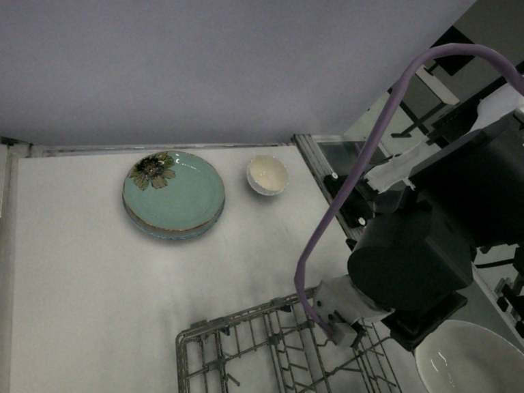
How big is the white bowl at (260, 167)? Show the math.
Actual size ≈ 12.1 cm
Opposite edges: (249, 163), (285, 187)
Size in the image = √((285 - 249)² + (187 - 163)²) = 43 px
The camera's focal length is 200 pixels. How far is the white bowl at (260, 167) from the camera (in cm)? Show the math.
Depth = focal length · actual size / size in the image = 200 · 12.1 / 43 = 56.3 cm
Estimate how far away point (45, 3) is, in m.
0.268
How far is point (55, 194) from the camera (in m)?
0.370
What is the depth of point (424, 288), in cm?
13.2
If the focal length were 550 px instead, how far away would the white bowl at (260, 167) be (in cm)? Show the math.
Depth = focal length · actual size / size in the image = 550 · 12.1 / 43 = 154.8 cm
